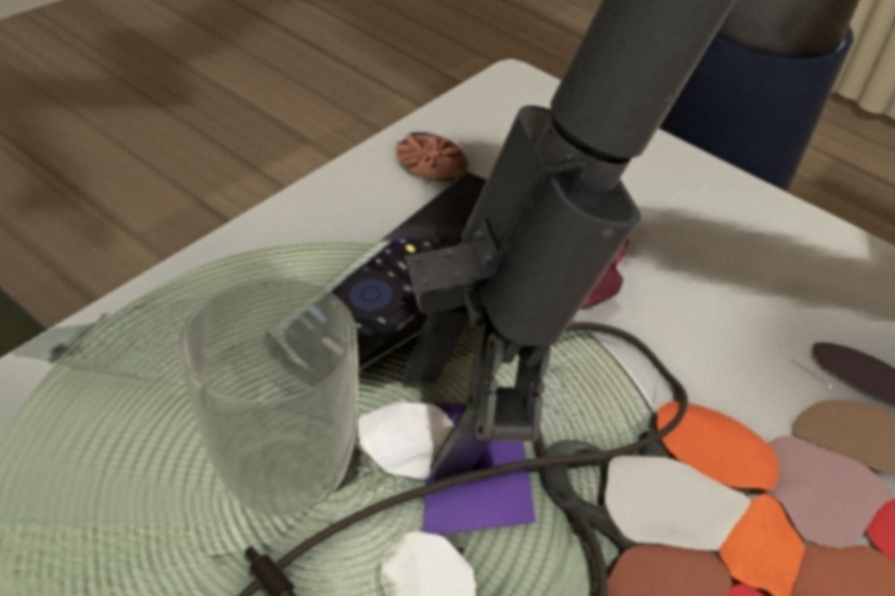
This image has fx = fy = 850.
Taking its longest dimension, the clear drinking glass at (x=261, y=442) measures about 12.6 centimeters.
Along the camera's viewing axis, the white fabric scrap at (x=395, y=431) is 50.4 centimeters out.
From the image, the width of the clear drinking glass at (x=261, y=442) is estimated at 8.0 centimeters.
